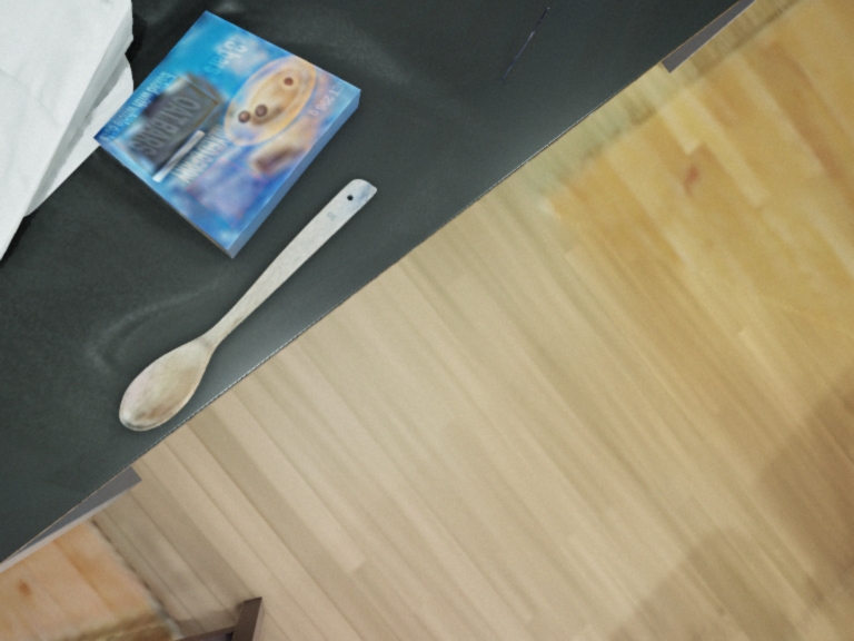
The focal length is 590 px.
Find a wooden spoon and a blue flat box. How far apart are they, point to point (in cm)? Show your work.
Wooden spoon: pixel (149, 410), depth ≈ 51.4 cm
Blue flat box: pixel (214, 153), depth ≈ 52.1 cm
Offset in the image plane ≈ 23.3 cm
Depth offset = 52.1 − 51.4 = 0.7 cm
Distance = √(offset in the image plane² + depth offset²) = √(23.3² + 0.7²) = 23.3 cm
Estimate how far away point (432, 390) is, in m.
1.339
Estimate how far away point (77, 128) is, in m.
0.509
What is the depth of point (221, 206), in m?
0.517
